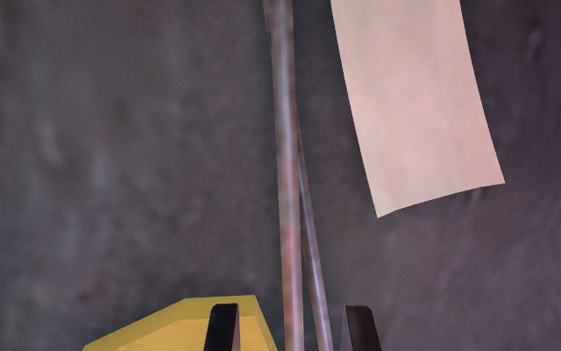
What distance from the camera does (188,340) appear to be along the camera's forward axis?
15.6 centimetres

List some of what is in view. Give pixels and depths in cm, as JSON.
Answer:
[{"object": "beige curved sheet", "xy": [413, 53], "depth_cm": 14.8}]

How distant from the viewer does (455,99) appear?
153 millimetres

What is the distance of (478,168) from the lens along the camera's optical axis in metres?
0.157

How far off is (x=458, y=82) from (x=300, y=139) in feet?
0.189

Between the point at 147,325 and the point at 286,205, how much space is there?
69 mm

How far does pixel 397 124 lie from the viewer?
155 millimetres

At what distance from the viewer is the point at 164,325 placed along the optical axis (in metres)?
0.154

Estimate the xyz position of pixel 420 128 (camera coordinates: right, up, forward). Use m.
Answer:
(0.049, 0.016, 0.156)

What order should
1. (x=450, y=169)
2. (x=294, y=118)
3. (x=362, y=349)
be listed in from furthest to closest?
1. (x=450, y=169)
2. (x=294, y=118)
3. (x=362, y=349)

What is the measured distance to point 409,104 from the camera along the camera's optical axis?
0.153m

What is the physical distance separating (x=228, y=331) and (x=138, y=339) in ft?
0.215

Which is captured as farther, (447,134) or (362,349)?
(447,134)

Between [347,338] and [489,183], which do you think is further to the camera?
[489,183]

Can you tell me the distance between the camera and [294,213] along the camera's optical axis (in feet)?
0.474

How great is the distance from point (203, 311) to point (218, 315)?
0.054m

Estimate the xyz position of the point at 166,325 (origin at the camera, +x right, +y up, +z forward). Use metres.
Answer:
(-0.039, -0.052, 0.153)

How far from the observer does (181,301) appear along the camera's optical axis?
0.167 m
